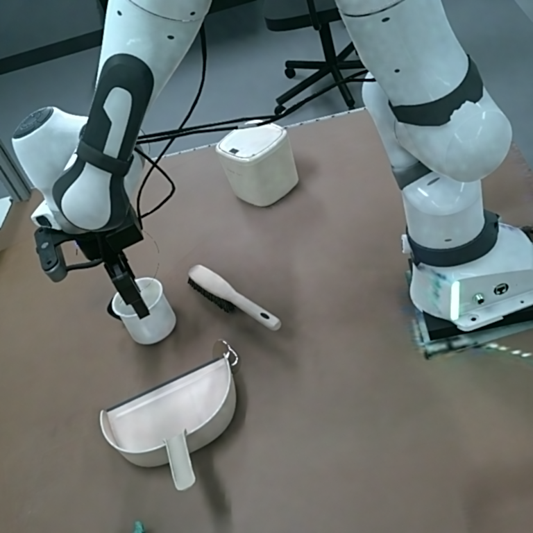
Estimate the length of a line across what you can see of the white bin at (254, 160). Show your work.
True span ≈ 14.7 cm
Edge pixels: (226, 174), (293, 158)
Span in pixels = sqrt((293 - 226)^2 + (174 - 158)^2) = 69 px
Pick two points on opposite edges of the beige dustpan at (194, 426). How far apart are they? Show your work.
True span ≈ 18.1 cm
Edge pixels: (126, 458), (235, 407)
Span in pixels = sqrt((235 - 126)^2 + (458 - 407)^2) = 120 px
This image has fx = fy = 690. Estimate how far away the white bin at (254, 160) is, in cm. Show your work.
Distance = focal length * true span / span in pixels = 690 * 14.7 / 69 = 147.0 cm
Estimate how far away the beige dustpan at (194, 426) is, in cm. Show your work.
Distance = focal length * true span / span in pixels = 690 * 18.1 / 120 = 104.1 cm
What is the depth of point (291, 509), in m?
0.942
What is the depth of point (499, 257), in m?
1.019
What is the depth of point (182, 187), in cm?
161.0
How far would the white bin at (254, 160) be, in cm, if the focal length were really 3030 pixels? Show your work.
Distance = focal length * true span / span in pixels = 3030 * 14.7 / 69 = 645.5 cm
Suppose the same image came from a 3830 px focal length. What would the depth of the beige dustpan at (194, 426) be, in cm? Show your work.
Distance = focal length * true span / span in pixels = 3830 * 18.1 / 120 = 577.7 cm
